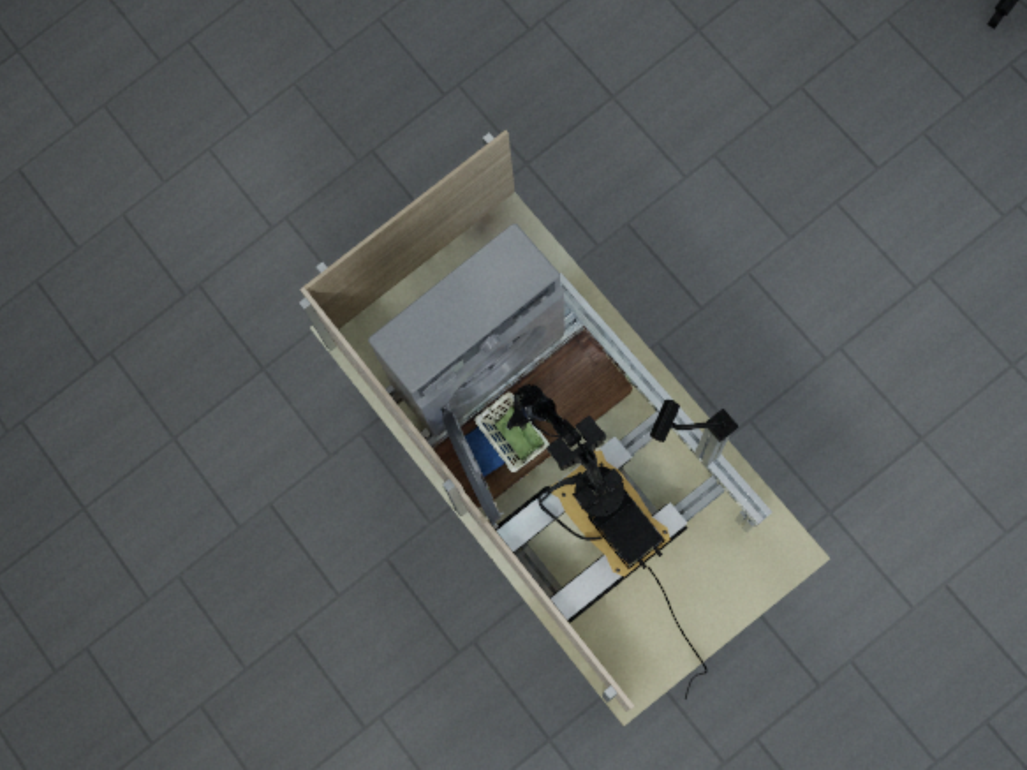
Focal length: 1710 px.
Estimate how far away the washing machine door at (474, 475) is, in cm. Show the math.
Actual span ~ 23.1 cm
Edge pixels: (444, 414), (497, 519)
Span in the image = sqrt((497 - 444)**2 + (519 - 414)**2) = 118 px
Distance = focal length * actual span / span in the image = 1710 * 23.1 / 118 = 334.8 cm
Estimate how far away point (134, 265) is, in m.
4.769
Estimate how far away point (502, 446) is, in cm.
361.6
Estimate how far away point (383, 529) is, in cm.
448.2
